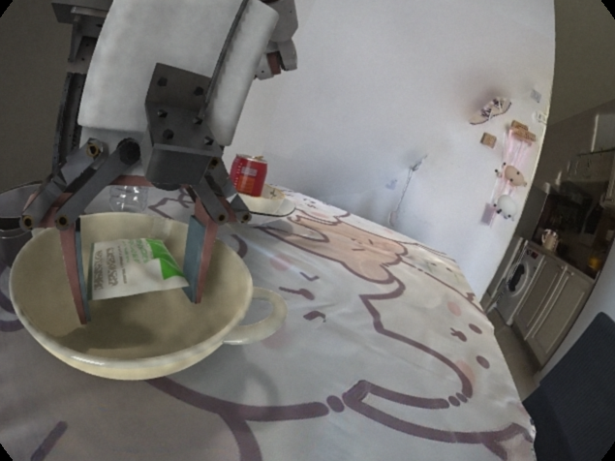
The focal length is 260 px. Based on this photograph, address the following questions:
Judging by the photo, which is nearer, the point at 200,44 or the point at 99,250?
the point at 200,44

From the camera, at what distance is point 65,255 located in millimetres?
87

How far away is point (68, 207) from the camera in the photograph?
0.258 feet

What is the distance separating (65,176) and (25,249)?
0.093 meters

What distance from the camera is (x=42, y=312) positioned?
0.301 feet

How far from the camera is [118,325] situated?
135mm

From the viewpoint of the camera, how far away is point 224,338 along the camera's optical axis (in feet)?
0.388

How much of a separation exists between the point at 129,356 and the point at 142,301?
61 millimetres

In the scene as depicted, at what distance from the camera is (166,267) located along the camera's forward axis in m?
0.158

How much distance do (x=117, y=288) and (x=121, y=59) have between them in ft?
0.407

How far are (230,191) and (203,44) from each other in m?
0.085

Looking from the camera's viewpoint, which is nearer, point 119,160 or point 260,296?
point 119,160

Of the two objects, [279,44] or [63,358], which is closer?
[63,358]

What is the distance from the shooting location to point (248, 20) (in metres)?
0.095

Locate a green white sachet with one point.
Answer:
[105,276]

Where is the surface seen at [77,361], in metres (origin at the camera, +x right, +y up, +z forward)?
(-0.096, -0.055, 0.067)

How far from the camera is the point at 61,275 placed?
0.131 metres

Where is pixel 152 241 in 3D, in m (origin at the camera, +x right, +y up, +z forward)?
(-0.129, -0.009, 0.188)
